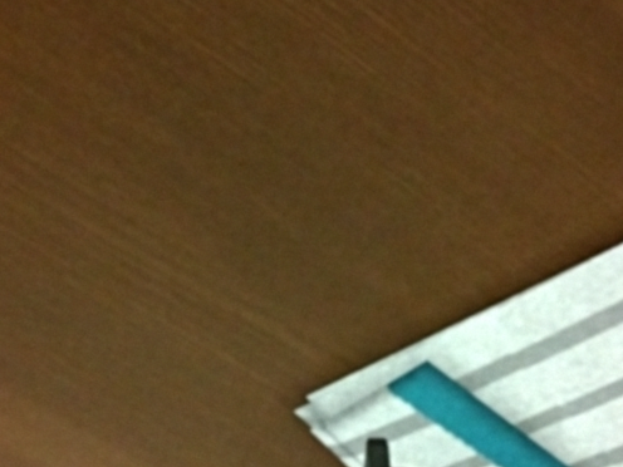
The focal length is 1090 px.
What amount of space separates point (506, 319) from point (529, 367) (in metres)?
0.020

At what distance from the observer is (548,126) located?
0.297 m

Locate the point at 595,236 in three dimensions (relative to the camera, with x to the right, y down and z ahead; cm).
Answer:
(8.1, 0.1, 31.6)

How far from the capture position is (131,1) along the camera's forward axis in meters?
0.293

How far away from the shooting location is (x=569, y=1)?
276mm

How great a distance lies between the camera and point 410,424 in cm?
35.5

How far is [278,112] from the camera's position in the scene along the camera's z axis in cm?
30.7

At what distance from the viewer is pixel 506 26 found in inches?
11.10

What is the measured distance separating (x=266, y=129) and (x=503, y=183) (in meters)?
0.068

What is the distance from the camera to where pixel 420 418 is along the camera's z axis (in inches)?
13.88

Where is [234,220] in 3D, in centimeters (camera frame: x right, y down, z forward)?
(-2.4, -0.4, 33.2)

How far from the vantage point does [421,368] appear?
340mm

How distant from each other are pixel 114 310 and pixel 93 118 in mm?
75

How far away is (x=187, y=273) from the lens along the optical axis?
1.141 ft

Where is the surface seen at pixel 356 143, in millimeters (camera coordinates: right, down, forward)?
(12, -25, 309)

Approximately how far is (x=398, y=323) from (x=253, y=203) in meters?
0.062

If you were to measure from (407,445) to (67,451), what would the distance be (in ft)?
0.448
